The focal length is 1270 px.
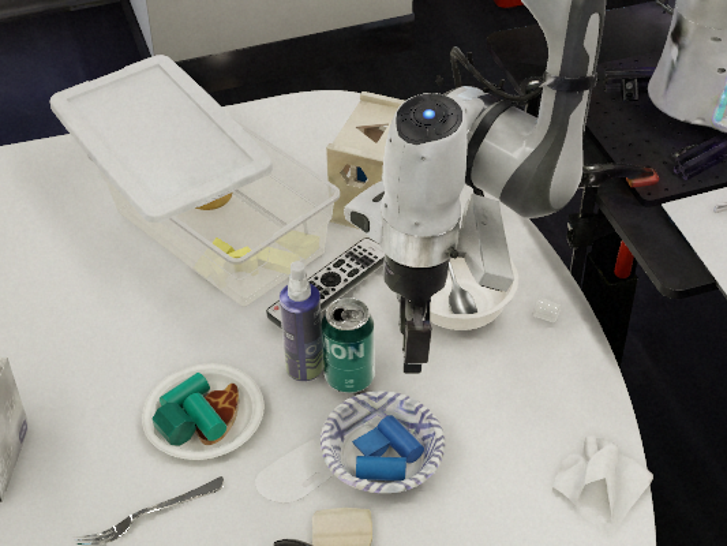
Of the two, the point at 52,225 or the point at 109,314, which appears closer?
the point at 109,314

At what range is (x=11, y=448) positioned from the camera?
1543 mm

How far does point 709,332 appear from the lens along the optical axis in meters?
2.71

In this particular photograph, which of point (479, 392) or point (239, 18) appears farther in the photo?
point (239, 18)

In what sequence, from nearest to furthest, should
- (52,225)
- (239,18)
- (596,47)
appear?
(596,47) < (52,225) < (239,18)

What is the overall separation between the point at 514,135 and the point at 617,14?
76.8 cm

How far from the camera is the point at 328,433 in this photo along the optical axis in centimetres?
153.5

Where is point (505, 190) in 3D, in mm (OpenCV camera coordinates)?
(149, -87, 1330)

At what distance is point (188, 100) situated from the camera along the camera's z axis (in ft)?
6.18

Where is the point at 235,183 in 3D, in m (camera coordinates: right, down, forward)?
(-0.176, -0.123, 1.744)

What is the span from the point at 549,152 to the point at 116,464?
0.66 meters

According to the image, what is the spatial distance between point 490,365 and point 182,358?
407 millimetres

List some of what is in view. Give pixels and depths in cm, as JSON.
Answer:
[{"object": "blue block", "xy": [373, 448], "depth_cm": 154.5}, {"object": "white bin lid", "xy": [139, 123], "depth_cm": 184.6}, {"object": "blue cylinder", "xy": [396, 427], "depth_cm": 155.4}, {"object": "crumpled white napkin", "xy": [581, 475], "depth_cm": 152.7}, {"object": "white plate", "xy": [238, 433], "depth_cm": 158.6}, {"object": "green soda can", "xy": [348, 315], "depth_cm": 156.6}]

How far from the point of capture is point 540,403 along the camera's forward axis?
1618mm

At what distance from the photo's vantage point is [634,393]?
259.6 centimetres

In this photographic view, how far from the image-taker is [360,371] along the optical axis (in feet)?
5.25

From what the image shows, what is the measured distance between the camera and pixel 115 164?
1.77 metres

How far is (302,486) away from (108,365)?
1.081 feet
